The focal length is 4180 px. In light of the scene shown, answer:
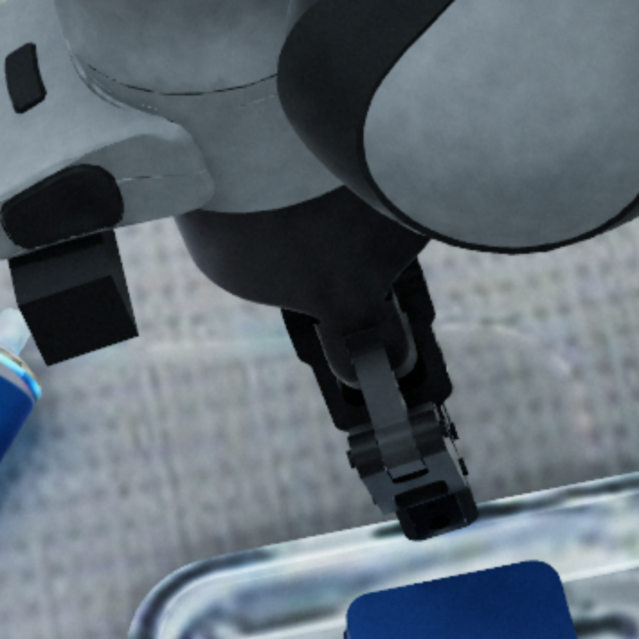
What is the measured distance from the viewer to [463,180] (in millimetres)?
903

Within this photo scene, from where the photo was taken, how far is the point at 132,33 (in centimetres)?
101.0

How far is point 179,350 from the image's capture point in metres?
1.28

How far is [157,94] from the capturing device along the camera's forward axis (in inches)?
40.18

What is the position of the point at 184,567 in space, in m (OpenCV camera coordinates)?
(-0.039, 0.073, 1.223)

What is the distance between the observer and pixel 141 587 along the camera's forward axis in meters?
1.24

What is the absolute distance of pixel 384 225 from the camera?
3.523 feet

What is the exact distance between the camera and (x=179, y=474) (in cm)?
125.8

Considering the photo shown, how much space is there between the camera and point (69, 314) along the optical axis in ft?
3.47

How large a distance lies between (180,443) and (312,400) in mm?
42

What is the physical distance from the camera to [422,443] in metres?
1.09

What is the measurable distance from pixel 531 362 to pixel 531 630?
0.427 feet

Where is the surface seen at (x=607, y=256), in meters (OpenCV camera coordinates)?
(0.089, -0.019, 1.293)

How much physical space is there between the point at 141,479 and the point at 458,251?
0.409ft

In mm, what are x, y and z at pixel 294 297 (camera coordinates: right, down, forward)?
(-7, -6, 1085)
